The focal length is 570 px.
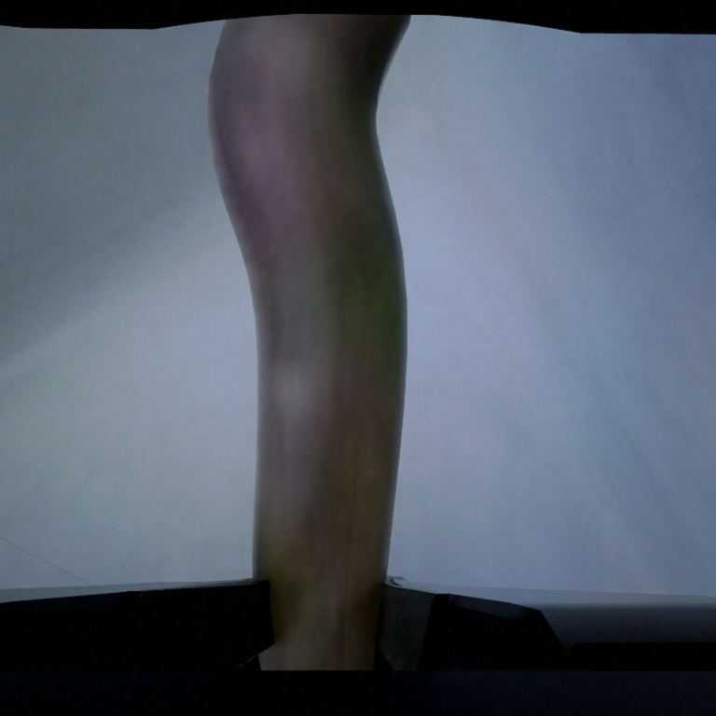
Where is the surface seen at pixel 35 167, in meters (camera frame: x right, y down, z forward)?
(-0.103, -0.061, 0.182)

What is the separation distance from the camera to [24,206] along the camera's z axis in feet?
0.64

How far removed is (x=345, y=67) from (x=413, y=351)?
0.546 ft

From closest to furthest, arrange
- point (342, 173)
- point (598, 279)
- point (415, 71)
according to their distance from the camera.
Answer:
point (342, 173), point (598, 279), point (415, 71)

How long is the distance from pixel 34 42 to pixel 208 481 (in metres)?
0.17

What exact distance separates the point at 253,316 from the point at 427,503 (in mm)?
108

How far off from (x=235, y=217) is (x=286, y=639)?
0.06 m

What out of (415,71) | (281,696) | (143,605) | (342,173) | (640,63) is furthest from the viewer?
(415,71)

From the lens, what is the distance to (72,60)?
152 mm

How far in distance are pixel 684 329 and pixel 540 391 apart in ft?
0.32

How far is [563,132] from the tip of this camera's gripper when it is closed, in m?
0.12

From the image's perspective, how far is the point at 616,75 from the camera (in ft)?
0.34

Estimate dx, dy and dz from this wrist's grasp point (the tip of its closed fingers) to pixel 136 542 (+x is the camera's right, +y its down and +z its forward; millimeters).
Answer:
(-93, 38, 157)

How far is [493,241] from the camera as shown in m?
0.22

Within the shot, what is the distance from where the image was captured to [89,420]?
0.837 feet

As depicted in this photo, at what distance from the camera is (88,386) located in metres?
0.26

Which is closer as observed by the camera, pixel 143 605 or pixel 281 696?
pixel 281 696

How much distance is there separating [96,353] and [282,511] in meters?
0.21

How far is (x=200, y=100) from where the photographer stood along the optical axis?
0.612 ft

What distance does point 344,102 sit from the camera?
0.242 ft

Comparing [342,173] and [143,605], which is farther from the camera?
[342,173]

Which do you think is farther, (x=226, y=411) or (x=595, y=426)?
(x=226, y=411)

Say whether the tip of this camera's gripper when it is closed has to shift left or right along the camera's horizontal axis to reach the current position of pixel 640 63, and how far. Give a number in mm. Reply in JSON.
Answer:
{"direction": "right", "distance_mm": 53}

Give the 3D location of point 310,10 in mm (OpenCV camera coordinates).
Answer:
(-1, -9, 15)

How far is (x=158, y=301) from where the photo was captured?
0.827 feet

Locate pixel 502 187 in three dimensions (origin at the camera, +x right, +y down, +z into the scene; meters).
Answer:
(0.051, -0.059, 0.198)

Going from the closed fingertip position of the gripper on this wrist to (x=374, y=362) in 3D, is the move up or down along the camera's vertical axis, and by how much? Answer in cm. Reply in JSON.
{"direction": "up", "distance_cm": 4.2}
